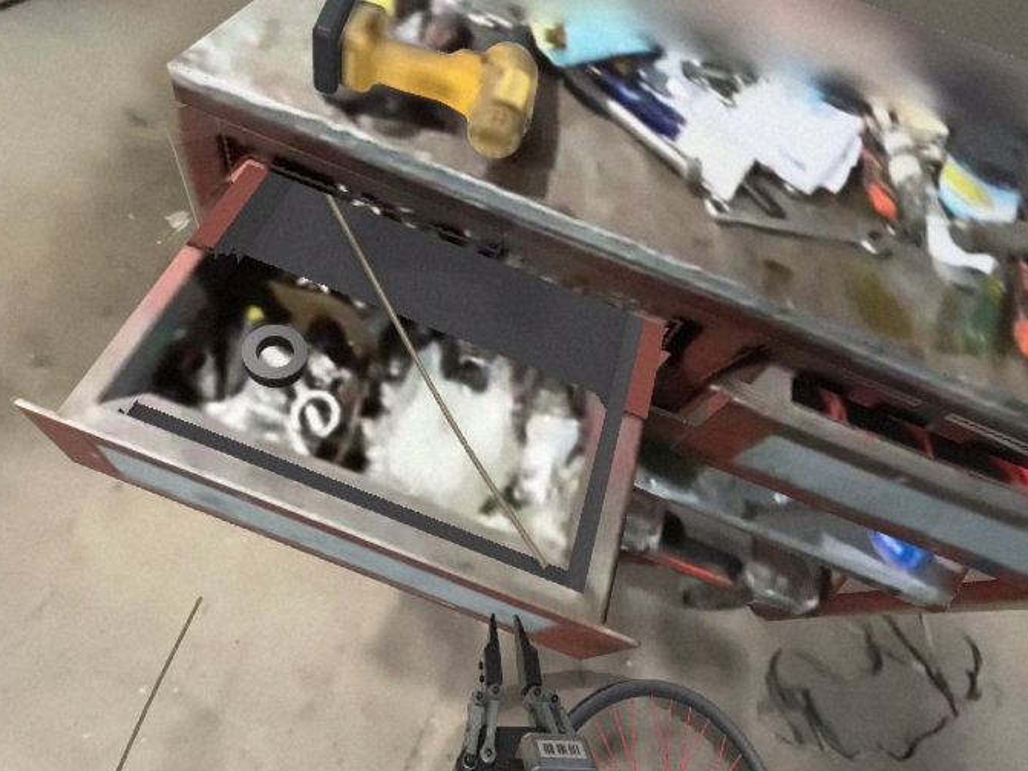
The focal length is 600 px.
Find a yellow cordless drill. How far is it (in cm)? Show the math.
Position in the image: (486, 95)
Endpoints: (314, 26), (532, 112)
Apparent size = sqrt((532 - 314)^2 + (112 - 26)^2) = 234 px
Actual size ≈ 19.2 cm
Distance from the camera = focal length * actual size / apparent size = 600 * 19.2 / 234 = 49.2 cm
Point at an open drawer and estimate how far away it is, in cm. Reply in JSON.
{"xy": [366, 433], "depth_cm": 55.0}
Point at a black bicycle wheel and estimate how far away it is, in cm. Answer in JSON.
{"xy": [589, 707], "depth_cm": 106.7}
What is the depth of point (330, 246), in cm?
63.7
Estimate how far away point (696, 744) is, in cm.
114.6
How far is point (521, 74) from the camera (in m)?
0.512
